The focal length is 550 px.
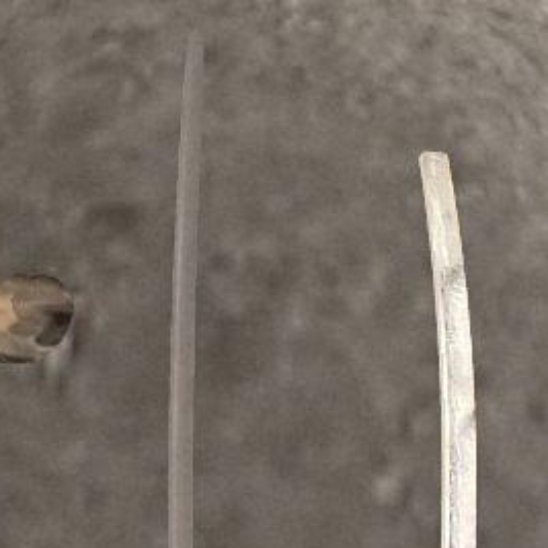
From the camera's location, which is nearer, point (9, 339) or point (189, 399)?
point (189, 399)

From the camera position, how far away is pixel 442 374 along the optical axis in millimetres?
126

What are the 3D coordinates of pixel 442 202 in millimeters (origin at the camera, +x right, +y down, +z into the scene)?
(45, -21, 143)

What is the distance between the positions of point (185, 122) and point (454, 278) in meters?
0.08

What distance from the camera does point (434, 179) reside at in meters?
0.15

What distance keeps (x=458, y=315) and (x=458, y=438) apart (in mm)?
30

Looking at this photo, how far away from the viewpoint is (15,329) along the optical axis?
11.6 centimetres

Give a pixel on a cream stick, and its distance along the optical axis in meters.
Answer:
(432, 169), 0.147 meters

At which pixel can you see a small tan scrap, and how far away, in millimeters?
(5, 310), 120 millimeters

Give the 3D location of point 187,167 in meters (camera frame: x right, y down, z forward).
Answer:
(-0.011, -0.015, 0.074)

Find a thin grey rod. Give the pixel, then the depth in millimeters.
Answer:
[183, 524], 57 millimeters

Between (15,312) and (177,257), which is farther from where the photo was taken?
(15,312)

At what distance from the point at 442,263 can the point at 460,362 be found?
0.03 metres

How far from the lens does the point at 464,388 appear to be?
123mm

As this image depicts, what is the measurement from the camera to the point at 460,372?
4.89 inches

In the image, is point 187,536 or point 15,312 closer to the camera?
point 187,536

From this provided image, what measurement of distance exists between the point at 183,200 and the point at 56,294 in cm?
6.9

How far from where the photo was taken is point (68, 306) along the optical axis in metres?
0.13

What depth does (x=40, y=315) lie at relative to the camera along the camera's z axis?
0.392ft

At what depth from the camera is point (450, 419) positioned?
0.393 feet
